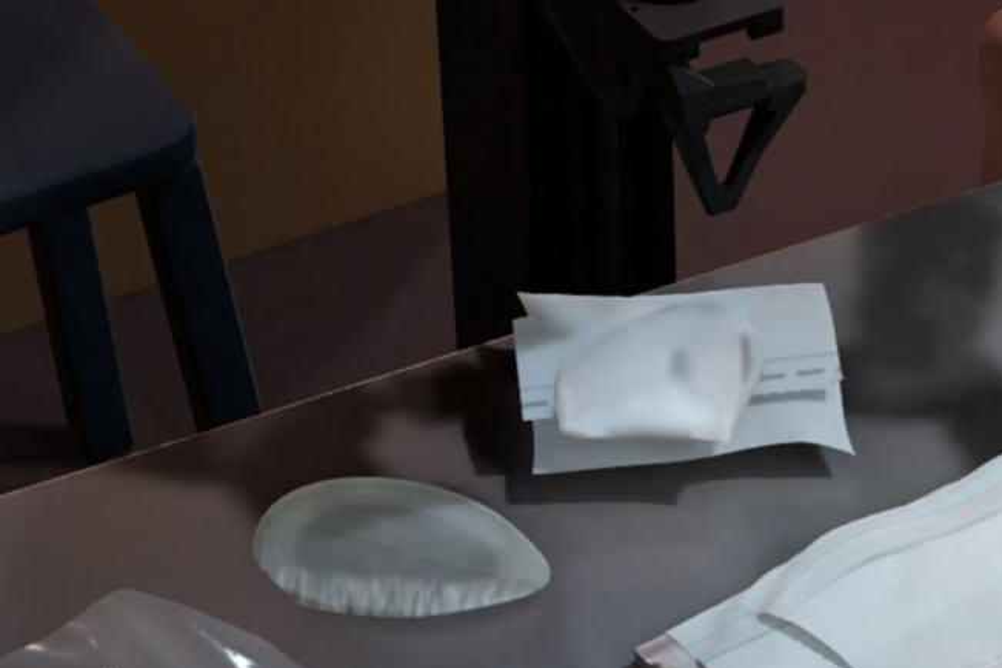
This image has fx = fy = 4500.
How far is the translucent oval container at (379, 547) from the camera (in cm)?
211.4
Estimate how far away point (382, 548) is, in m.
2.10
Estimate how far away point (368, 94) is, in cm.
363.4
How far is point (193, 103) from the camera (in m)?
3.55
